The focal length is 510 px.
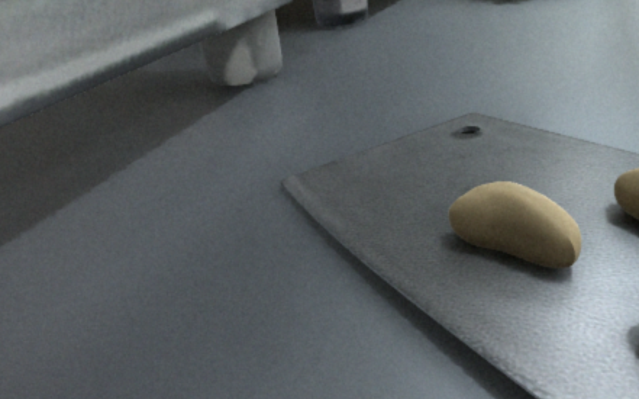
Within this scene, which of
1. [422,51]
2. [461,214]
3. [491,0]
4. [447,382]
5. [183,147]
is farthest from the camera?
[491,0]

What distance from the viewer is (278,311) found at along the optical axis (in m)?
0.123

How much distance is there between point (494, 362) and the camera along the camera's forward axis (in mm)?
92

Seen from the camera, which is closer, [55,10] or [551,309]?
[551,309]

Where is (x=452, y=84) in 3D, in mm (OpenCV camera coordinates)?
(67, -58, 255)

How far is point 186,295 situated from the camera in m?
0.135

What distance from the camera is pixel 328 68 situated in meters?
0.319

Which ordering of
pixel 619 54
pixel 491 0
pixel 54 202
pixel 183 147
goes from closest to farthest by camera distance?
pixel 54 202 < pixel 183 147 < pixel 619 54 < pixel 491 0

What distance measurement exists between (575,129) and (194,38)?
16.7 centimetres

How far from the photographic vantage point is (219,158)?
8.44 inches

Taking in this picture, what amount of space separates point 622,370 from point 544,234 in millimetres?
31

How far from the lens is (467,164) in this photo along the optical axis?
0.547 feet

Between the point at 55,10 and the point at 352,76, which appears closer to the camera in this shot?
the point at 55,10

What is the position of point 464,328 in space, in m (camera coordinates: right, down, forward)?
(0.029, 0.026, 0.101)

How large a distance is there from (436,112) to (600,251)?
122 mm

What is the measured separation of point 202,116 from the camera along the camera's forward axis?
269 mm

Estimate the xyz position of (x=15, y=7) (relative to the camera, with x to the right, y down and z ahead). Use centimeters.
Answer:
(-8.9, -5.6, 15.3)

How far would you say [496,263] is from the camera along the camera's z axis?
0.385 feet

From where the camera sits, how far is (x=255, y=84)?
31.1 cm

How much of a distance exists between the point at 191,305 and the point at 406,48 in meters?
0.258

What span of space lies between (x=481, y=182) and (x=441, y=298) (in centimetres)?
5.6

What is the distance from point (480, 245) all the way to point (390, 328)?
31 millimetres

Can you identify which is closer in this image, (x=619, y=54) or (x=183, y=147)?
(x=183, y=147)
